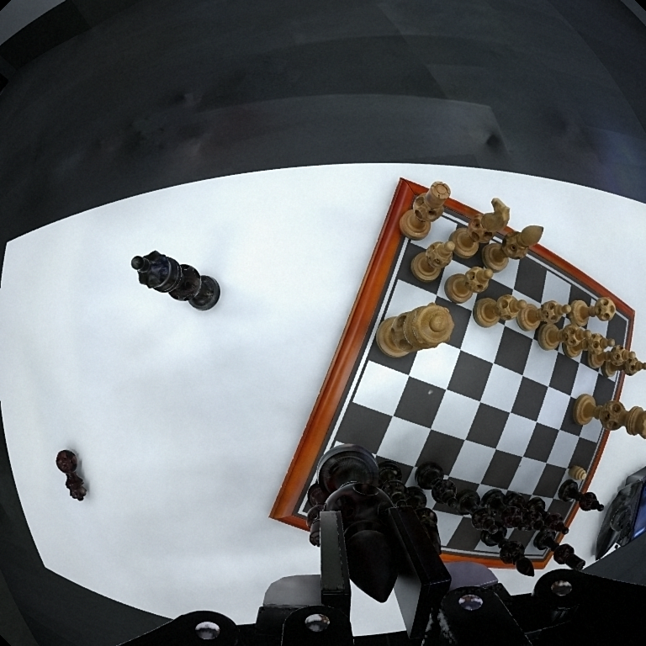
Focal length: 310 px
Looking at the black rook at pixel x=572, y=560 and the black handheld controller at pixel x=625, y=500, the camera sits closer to the black rook.
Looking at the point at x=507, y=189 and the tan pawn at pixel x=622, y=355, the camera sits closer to the tan pawn at pixel x=622, y=355.
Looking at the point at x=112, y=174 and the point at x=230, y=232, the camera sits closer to the point at x=230, y=232.
